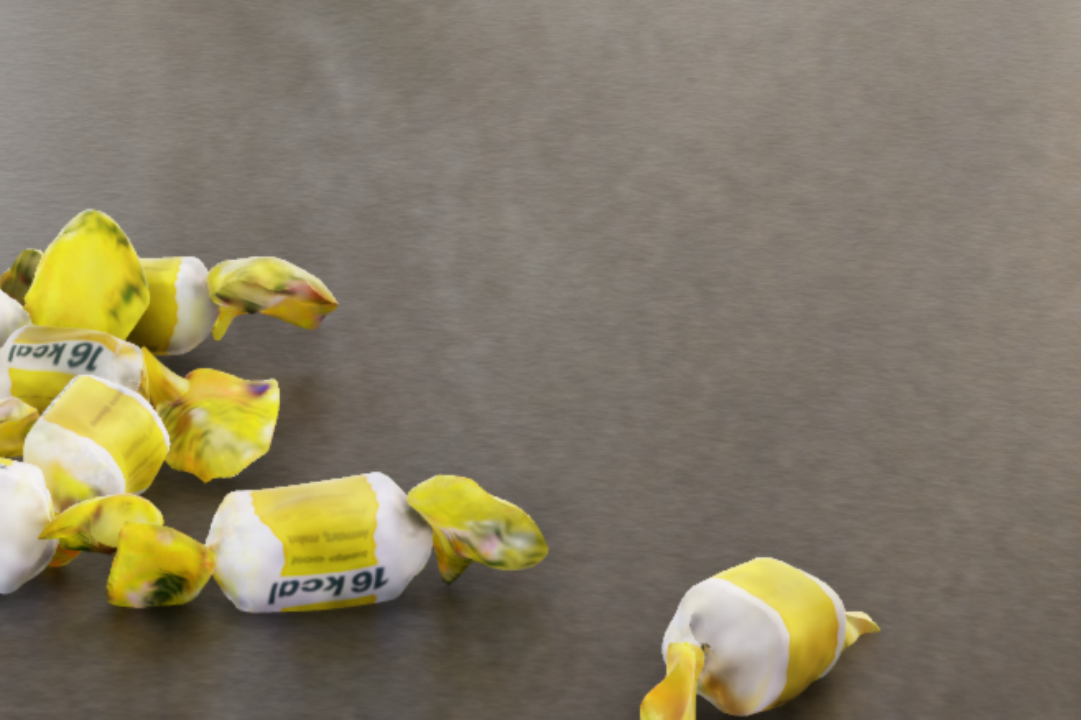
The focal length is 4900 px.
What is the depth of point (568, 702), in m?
0.59
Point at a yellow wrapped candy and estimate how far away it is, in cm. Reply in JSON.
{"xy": [323, 567], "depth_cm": 61.2}
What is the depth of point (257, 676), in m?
0.59
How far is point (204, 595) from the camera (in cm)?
61.9
